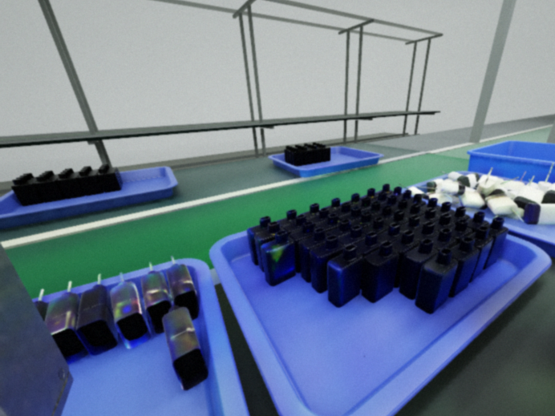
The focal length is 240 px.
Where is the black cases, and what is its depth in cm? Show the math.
Position in the image: (107, 183)
Opposite edges: (64, 170), (69, 198)
Span in the image = √((69 − 64)² + (198 − 170)²) = 28 px
Actual span ≈ 8.4 cm
Depth = focal length × actual span / span in the image = 240 × 8.4 / 28 = 72.0 cm
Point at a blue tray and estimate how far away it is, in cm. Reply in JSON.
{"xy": [367, 380], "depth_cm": 21.1}
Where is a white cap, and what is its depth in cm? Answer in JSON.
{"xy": [503, 201], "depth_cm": 47.9}
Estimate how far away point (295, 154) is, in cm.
92.9
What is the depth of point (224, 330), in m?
0.224
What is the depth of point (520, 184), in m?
0.543
